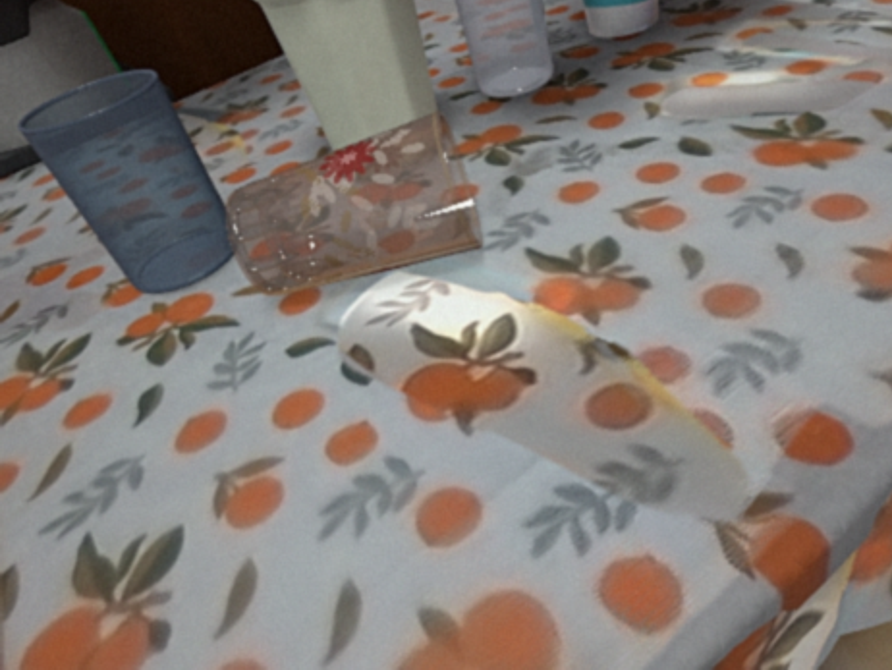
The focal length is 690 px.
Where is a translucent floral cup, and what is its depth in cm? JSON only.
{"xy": [389, 221], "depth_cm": 29.6}
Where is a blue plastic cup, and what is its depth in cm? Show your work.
Pixel: (159, 223)
Edge pixels: (80, 87), (182, 287)
Span in the image = sqrt((182 - 80)**2 + (287 - 87)**2) = 225 px
Real span ~ 11.7 cm
Depth = focal length * real span / span in the image = 690 * 11.7 / 225 = 35.9 cm
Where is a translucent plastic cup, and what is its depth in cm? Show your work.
Pixel: (495, 45)
Edge pixels: (463, 34), (544, 14)
Span in the image = sqrt((544 - 463)**2 + (34 - 14)**2) = 83 px
Real span ~ 5.5 cm
Depth = focal length * real span / span in the image = 690 * 5.5 / 83 = 45.7 cm
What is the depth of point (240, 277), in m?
0.364
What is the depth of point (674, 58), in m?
0.458
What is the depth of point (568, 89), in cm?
45.9
